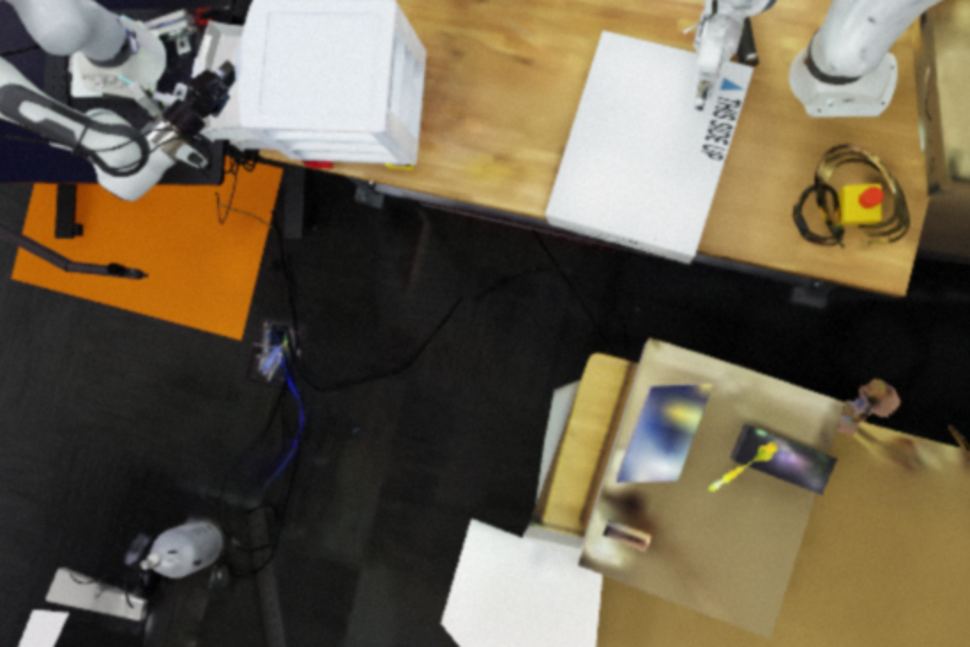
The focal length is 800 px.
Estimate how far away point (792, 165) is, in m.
1.782
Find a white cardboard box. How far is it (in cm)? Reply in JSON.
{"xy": [640, 115], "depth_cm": 172.3}
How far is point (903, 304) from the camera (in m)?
2.410
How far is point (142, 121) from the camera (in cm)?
200.5
